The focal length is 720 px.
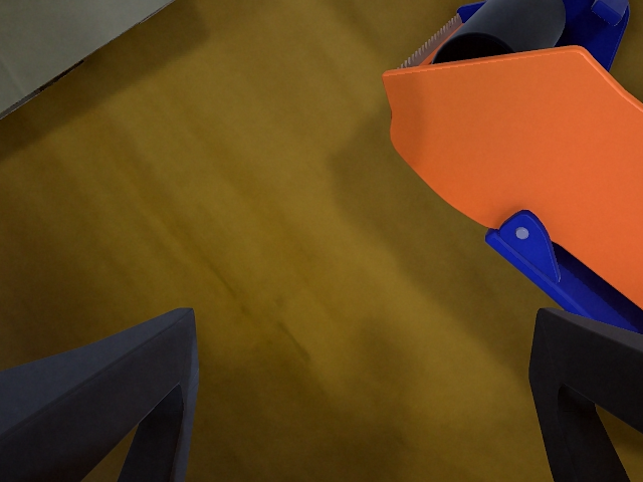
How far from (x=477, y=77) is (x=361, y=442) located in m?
0.200

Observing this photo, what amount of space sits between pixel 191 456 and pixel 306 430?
83 millimetres

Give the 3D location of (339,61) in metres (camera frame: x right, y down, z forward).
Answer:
(0.005, -0.054, 0.220)

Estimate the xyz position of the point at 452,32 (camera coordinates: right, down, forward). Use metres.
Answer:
(0.034, -0.053, 0.186)

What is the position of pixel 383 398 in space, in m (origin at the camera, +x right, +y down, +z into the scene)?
(0.024, 0.062, 0.285)

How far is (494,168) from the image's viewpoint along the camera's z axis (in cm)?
15.1

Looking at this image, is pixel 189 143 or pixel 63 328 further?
pixel 63 328

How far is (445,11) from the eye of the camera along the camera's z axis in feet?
0.650

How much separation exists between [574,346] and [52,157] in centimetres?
24.8

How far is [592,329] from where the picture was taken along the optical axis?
0.327 ft

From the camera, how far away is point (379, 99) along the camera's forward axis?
8.67 inches

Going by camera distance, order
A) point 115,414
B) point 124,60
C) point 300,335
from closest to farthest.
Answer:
point 115,414 → point 124,60 → point 300,335

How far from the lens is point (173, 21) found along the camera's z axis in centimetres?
23.8

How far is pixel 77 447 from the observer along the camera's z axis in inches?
2.73

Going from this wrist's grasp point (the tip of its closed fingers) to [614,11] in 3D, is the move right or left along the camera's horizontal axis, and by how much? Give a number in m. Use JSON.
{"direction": "right", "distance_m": 0.058}

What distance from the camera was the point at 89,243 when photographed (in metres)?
0.316

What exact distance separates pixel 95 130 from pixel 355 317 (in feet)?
0.403

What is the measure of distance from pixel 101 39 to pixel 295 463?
20.7 centimetres

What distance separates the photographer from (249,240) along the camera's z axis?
27.3cm

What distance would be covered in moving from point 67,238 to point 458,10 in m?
0.206

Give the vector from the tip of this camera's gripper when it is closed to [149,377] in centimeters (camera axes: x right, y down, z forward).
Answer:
(-3.0, 0.0, -3.2)

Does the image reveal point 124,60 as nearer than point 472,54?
No

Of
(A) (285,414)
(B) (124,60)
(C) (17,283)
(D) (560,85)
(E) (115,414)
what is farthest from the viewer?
(C) (17,283)

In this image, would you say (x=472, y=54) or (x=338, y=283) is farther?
(x=338, y=283)

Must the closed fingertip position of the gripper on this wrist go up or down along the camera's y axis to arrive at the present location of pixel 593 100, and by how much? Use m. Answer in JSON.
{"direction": "up", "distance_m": 0.043}

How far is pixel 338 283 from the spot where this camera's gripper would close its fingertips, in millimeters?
140

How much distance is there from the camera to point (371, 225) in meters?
0.245
